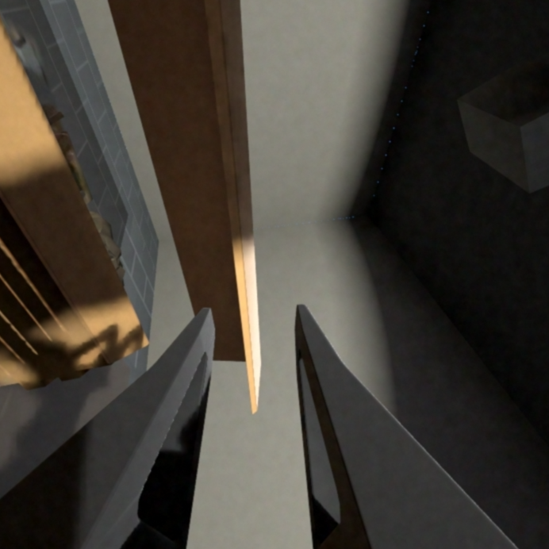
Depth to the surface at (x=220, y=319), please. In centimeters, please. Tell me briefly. Measured from the camera, the surface at (x=220, y=319) is 21.2 centimeters away.
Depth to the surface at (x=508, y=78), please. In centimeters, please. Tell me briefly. Measured from the camera, the surface at (x=508, y=78) is 10.3 centimeters away.
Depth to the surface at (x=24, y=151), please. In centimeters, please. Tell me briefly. Measured from the camera, the surface at (x=24, y=151) is 19.0 centimeters away.
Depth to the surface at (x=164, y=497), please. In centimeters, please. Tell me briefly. Measured from the camera, the surface at (x=164, y=497) is 8.0 centimeters away.
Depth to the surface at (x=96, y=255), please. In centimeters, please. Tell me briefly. Measured from the camera, the surface at (x=96, y=255) is 25.3 centimeters away.
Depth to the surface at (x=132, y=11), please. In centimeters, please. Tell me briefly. Measured from the camera, the surface at (x=132, y=11) is 10.1 centimeters away.
